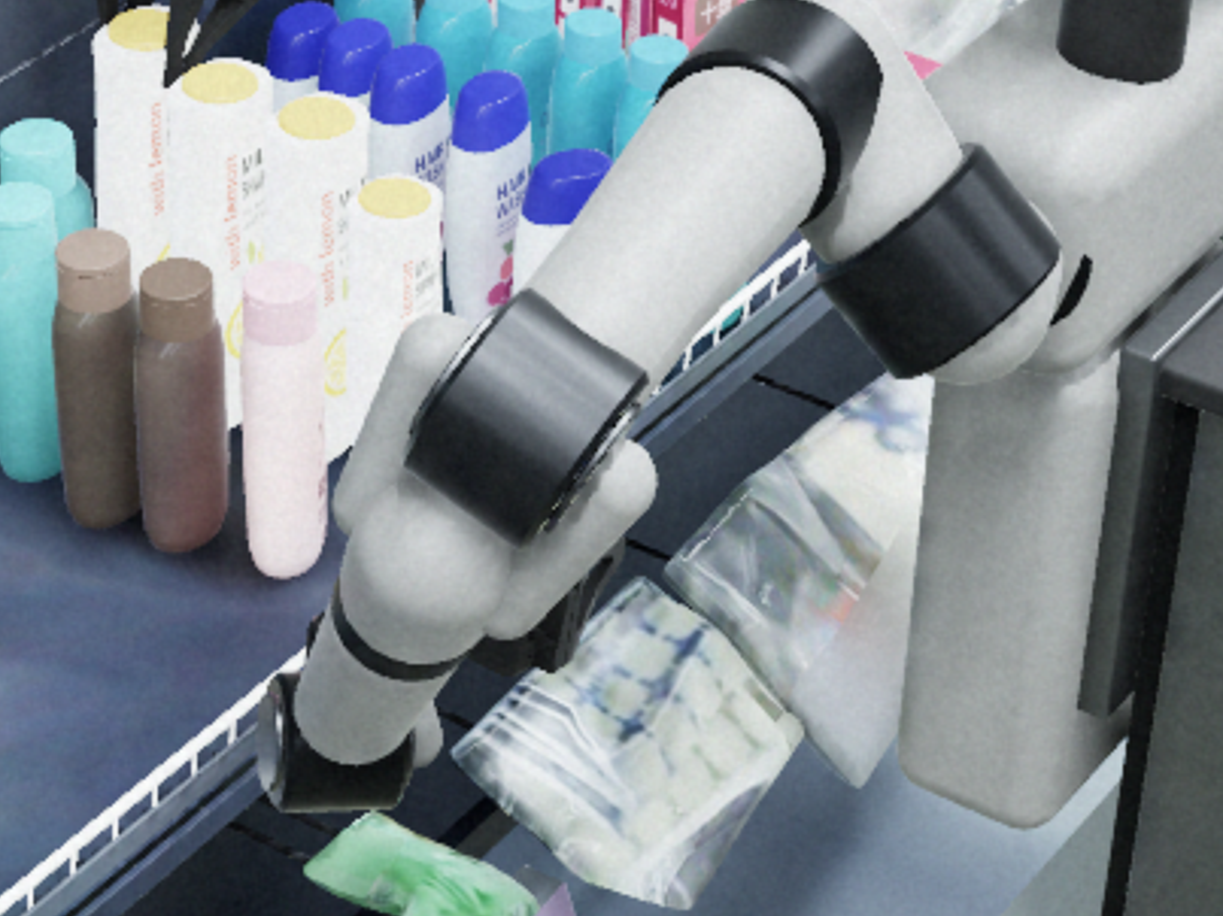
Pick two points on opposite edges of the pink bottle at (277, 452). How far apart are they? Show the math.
True span ≈ 4.4 cm
Edges: (242, 454), (324, 451)
Apparent span = √((324 - 242)² + (454 - 451)²) = 82 px
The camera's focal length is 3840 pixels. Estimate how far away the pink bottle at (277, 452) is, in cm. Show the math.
Depth = focal length · true span / apparent span = 3840 · 4.4 / 82 = 206.0 cm
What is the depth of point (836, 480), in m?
2.541
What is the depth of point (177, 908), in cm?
262.8
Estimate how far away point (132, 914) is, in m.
2.579
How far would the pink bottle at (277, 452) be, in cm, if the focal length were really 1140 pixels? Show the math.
Depth = focal length · true span / apparent span = 1140 · 4.4 / 82 = 61.2 cm
